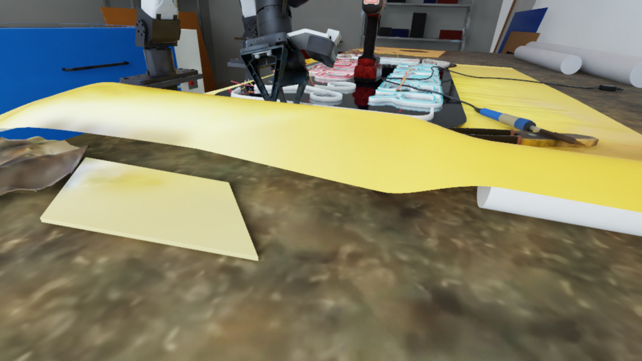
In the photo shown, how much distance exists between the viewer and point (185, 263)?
0.716ft

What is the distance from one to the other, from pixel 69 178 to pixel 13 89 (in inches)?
67.55

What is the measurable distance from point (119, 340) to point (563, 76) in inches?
60.14

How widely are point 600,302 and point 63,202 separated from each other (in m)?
0.42

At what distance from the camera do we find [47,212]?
260 millimetres

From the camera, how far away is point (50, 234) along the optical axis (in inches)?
9.52

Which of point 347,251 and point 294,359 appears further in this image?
point 347,251

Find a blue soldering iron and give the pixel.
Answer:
[510, 119]

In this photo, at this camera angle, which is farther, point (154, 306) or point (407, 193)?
point (407, 193)

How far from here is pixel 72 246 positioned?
230 millimetres

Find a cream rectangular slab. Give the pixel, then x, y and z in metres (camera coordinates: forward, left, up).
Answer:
(178,218), at (0.259, 0.118, -0.031)

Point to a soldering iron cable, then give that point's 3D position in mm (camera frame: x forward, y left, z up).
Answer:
(605, 88), at (913, -832, 268)

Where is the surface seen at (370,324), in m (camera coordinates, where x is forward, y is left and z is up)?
(0.179, -0.028, -0.083)

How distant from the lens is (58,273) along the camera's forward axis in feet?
0.68

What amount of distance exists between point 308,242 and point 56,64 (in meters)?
2.04

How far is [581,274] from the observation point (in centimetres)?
22.2

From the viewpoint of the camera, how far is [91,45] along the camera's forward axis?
5.783 feet

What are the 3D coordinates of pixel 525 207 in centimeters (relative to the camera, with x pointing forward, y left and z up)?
(26.8, -17.5, -2.3)

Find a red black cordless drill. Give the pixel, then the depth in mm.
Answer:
(367, 74), 854 mm

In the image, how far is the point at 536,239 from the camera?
25.8cm

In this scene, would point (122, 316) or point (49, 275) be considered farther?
point (49, 275)
